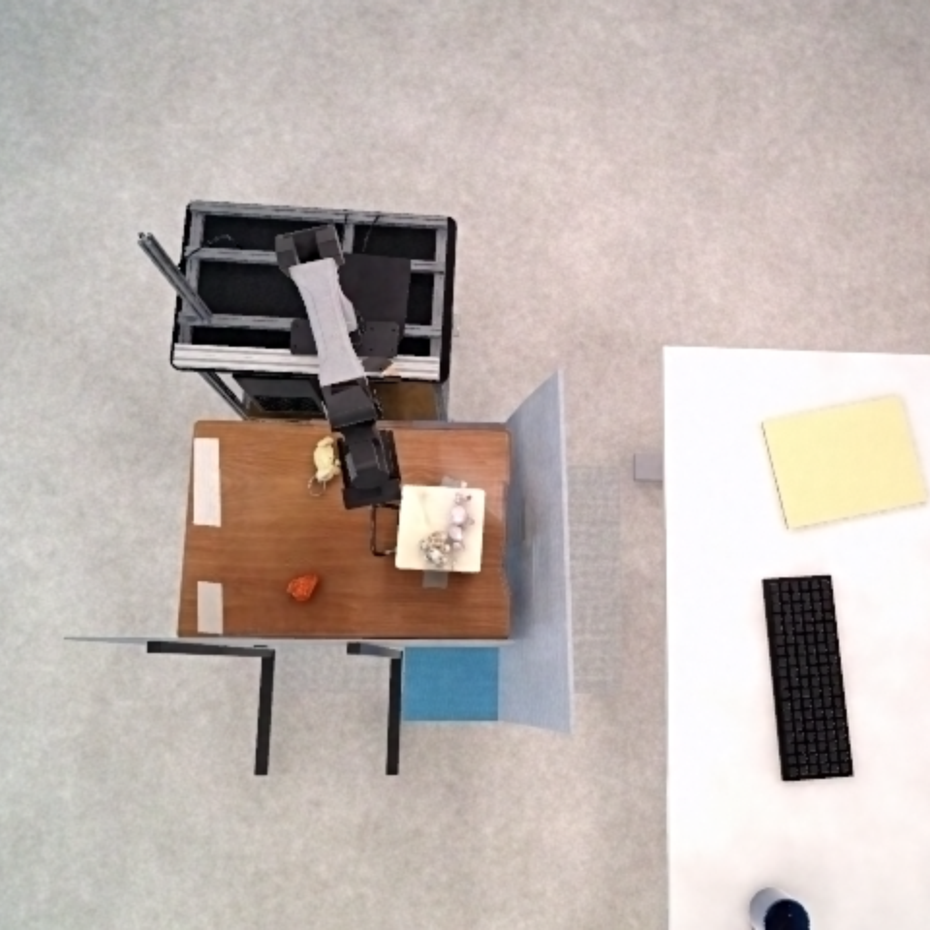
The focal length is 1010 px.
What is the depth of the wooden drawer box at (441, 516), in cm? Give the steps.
Physical size ≈ 20.7 cm
Edges: (436, 586), (445, 476)
Size in the image = √((445 - 436)² + (586 - 476)²) = 110 px
Depth = focal length × physical size / size in the image = 1010 × 20.7 / 110 = 190.1 cm
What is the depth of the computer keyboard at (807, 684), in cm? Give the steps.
Physical size ≈ 35.6 cm
Edges: (797, 577), (817, 778)
Size in the image = √((817 - 797)² + (778 - 577)²) = 202 px
Depth = focal length × physical size / size in the image = 1010 × 35.6 / 202 = 178.0 cm
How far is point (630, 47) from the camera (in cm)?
286.6
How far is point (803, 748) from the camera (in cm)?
179.7
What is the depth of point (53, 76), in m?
2.691
